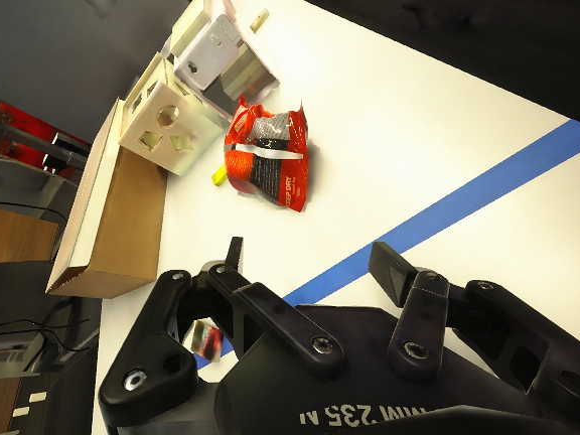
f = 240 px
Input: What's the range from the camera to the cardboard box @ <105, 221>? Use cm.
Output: That's 38.6 cm.
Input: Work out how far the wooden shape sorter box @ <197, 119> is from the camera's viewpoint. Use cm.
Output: Maybe 43.4 cm.
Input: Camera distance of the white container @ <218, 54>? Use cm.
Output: 34.8 cm from the camera.
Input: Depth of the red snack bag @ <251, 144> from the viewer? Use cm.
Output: The red snack bag @ <251, 144> sits about 30.1 cm away.
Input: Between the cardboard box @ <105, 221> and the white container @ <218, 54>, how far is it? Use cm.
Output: That's roughly 33.5 cm.
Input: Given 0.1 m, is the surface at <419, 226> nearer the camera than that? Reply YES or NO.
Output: NO.
